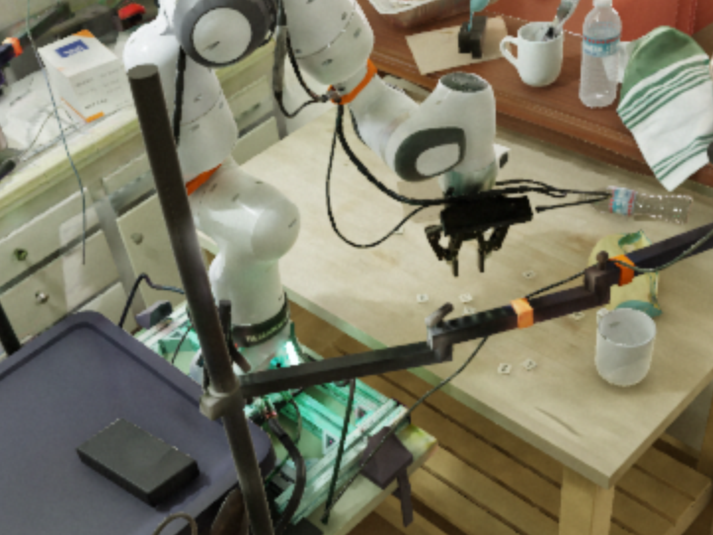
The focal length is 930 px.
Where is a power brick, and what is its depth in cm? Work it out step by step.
Location: (127, 453)
Opposite edges: (120, 487), (153, 436)
Size in the image = √((153 - 120)² + (487 - 436)²) = 61 px
Actual size ≈ 8.2 cm
Distance = focal length · actual size / size in the image = 930 · 8.2 / 61 = 125.0 cm
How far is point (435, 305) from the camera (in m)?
1.618
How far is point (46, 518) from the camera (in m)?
1.261
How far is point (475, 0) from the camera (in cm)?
182.5
